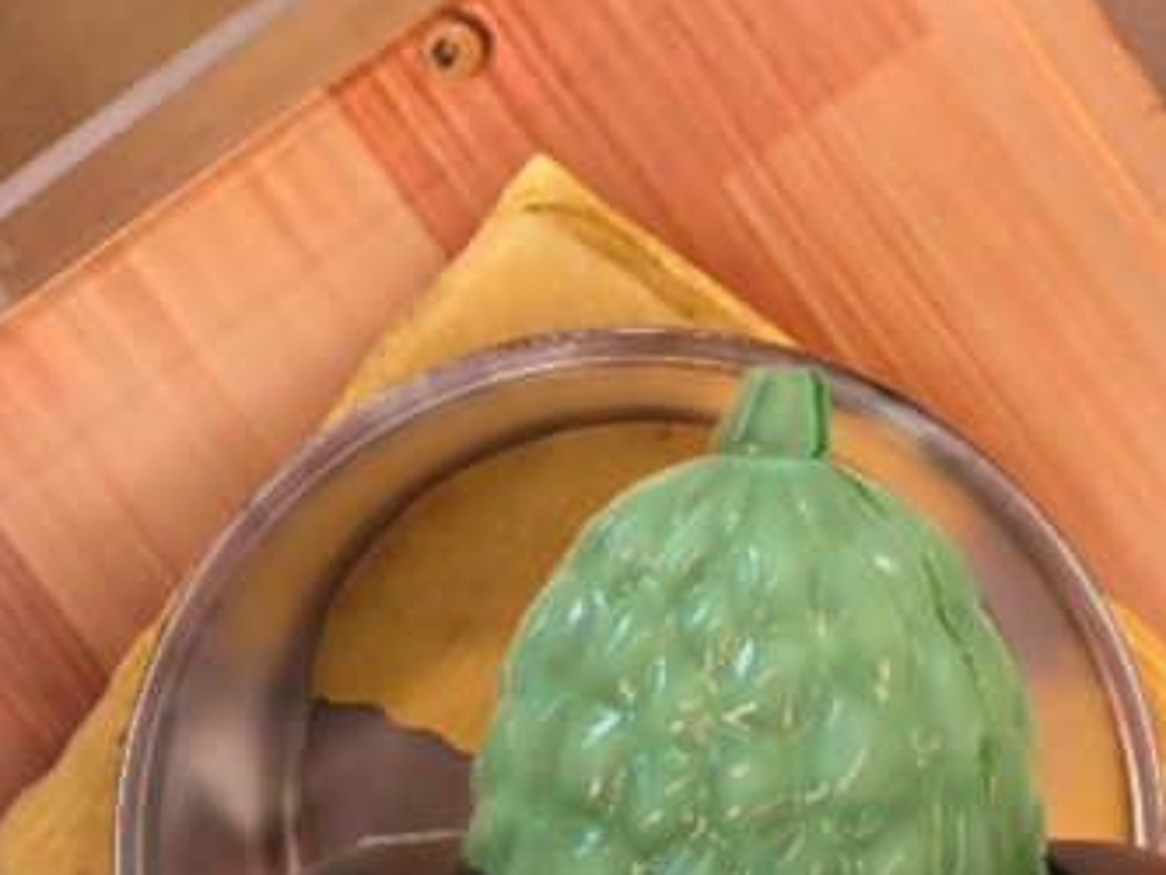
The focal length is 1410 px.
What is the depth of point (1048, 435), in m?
0.162
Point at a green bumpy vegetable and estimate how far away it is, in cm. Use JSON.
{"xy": [677, 715], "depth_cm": 8.4}
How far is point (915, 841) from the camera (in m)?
0.084
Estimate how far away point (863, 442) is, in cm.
13.9
